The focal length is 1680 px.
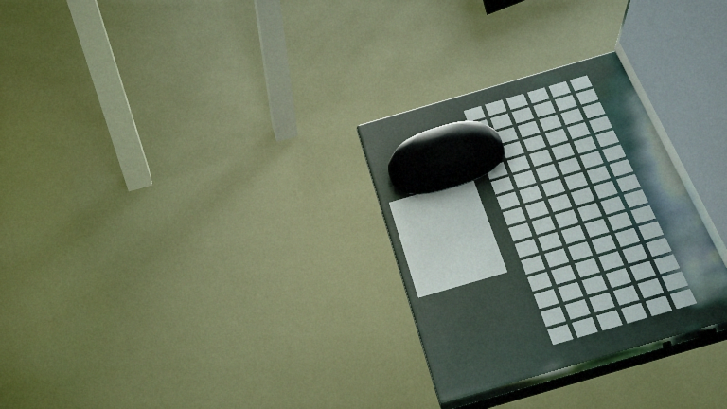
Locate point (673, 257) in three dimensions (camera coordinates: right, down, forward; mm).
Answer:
(229, 40, 1240)

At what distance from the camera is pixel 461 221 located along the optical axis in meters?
1.314

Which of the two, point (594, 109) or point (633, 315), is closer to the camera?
point (633, 315)

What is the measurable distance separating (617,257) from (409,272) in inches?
6.25

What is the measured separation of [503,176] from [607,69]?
146 mm

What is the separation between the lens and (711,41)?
1.234m

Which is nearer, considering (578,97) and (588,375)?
(588,375)

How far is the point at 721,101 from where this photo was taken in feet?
4.003

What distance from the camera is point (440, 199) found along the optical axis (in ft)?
4.384

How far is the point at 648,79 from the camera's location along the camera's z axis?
4.426 ft

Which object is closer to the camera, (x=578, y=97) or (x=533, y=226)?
(x=533, y=226)

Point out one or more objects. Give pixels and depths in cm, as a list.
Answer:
- computer mouse [408,168]: 133.4 cm

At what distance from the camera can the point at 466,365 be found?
120.8cm

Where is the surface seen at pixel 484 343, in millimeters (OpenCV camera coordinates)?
(88, 101, 1220)

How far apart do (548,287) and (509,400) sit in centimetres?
9.7

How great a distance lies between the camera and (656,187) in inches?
51.04

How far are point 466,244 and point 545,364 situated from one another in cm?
14.0

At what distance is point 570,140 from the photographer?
1.354 m
